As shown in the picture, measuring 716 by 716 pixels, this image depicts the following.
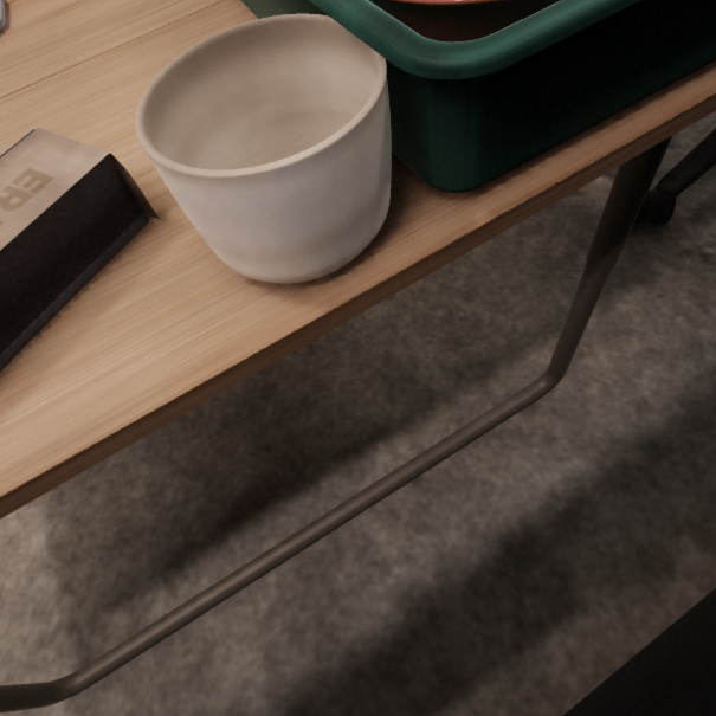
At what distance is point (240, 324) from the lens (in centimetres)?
21.8

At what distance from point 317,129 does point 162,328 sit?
0.12 meters

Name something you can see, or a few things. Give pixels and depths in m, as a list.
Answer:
- office chair [713, 152]: 0.668 m
- off-white cup [315, 160]: 0.165 m

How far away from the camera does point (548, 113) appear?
215mm

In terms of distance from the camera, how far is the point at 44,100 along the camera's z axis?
339 millimetres

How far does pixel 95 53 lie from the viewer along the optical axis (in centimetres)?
36.1

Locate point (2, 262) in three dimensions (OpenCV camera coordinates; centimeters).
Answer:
(-14.5, -3.9, 20.5)

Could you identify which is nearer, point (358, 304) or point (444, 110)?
point (444, 110)

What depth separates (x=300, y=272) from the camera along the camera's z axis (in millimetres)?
209

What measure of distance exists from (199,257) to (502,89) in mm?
151

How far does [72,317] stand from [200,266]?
63 millimetres

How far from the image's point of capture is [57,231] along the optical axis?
219 millimetres

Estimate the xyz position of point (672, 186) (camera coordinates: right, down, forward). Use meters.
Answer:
(0.417, -0.228, 0.664)

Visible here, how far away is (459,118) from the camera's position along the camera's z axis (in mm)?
195

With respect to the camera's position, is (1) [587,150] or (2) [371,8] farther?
(1) [587,150]

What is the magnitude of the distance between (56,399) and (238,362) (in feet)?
0.26

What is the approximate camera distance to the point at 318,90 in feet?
0.77
